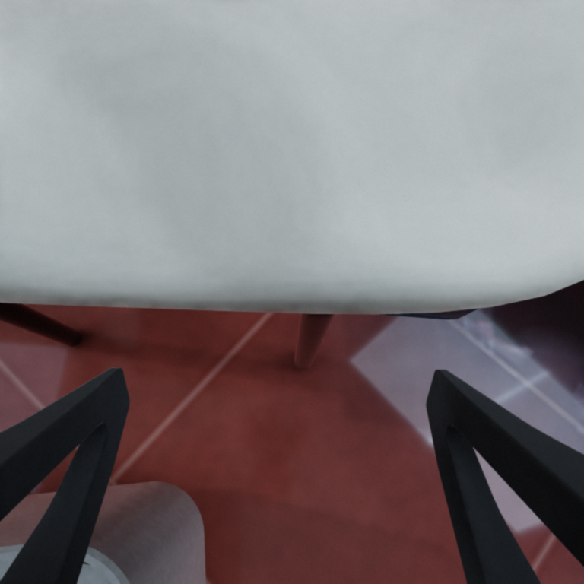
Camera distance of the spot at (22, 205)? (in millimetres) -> It's 94 mm away.
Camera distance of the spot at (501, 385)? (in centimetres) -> Close to 49.9 cm.
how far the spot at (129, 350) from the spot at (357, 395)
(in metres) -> Somewhere around 0.279 m.
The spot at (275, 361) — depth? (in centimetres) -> That's 49.6 cm.
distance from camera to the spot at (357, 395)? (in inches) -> 19.3 in from the camera.
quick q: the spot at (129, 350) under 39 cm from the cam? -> no
